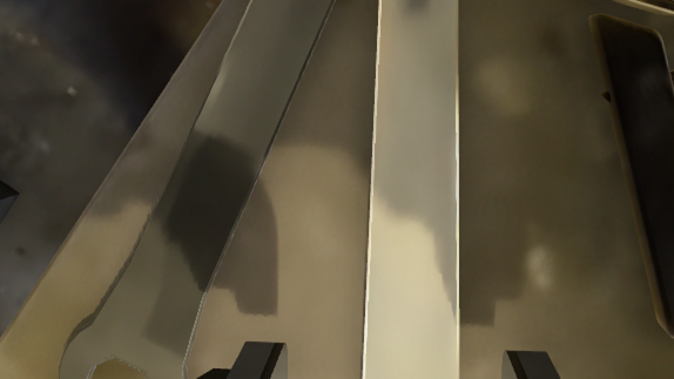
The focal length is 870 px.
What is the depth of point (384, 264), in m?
0.17
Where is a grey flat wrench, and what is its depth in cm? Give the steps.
Location: (420, 83)
Edges: (372, 145), (459, 145)
Apparent span = 459 - 372 = 87 px
Real span: about 1.7 cm
Depth = focal length * real span / apparent span = 870 * 1.7 / 87 = 17.0 cm
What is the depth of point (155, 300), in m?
0.18
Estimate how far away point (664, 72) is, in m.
0.16
